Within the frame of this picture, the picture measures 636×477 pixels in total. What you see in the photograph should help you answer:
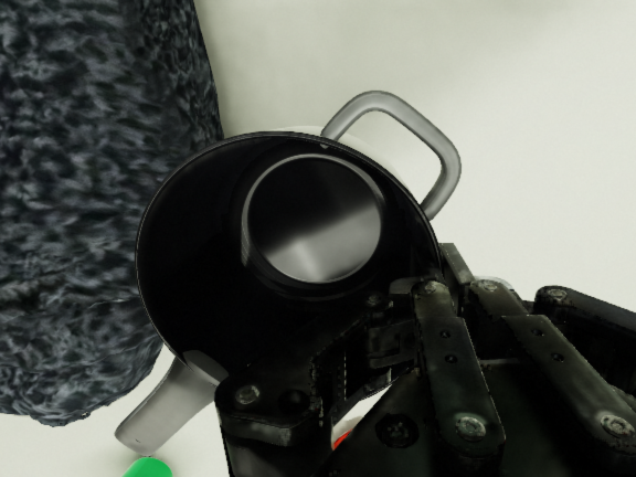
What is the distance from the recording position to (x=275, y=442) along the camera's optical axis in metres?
0.081

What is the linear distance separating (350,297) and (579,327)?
6.5cm

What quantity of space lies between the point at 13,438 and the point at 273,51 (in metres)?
0.537

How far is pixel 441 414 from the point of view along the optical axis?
0.074 m

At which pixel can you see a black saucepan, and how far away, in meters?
(264, 210), 0.228 meters

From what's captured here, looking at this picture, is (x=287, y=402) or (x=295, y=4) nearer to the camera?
(x=287, y=402)

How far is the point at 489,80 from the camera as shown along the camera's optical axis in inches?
11.61

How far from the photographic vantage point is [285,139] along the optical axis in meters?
0.207

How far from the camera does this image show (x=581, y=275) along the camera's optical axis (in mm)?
340

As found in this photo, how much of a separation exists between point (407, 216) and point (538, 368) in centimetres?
13.0

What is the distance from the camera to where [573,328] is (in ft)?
0.381

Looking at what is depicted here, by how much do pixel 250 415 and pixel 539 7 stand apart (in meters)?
0.322

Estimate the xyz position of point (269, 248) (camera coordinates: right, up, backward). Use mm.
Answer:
(-27, -6, -237)

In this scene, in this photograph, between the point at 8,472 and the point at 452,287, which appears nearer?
the point at 452,287

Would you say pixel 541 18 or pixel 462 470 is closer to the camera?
pixel 462 470

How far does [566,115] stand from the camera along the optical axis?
0.971 feet

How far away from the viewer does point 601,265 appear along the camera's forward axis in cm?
33.4

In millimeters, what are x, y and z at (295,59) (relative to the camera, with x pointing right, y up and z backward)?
(-16, 136, -309)
